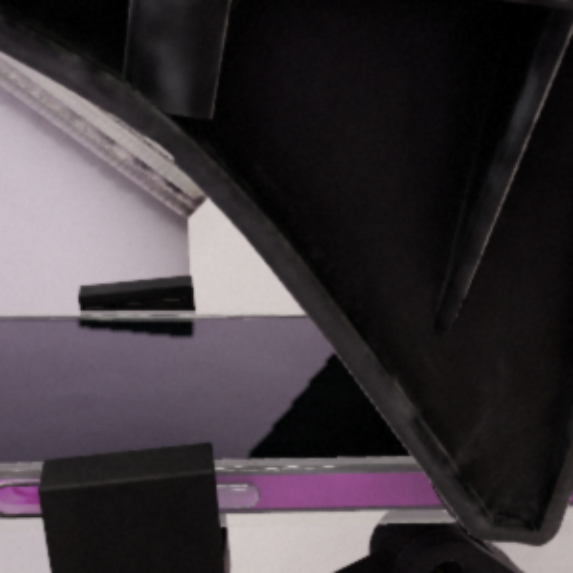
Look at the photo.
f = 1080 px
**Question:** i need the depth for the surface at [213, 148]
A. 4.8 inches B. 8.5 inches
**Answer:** A

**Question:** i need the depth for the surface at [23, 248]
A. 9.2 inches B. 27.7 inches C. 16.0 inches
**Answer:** B

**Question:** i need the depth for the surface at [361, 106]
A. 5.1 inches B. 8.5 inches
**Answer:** A

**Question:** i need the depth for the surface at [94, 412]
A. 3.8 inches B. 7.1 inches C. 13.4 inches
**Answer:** B

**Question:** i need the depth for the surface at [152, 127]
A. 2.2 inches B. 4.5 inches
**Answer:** B

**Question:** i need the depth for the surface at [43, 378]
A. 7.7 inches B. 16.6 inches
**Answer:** A

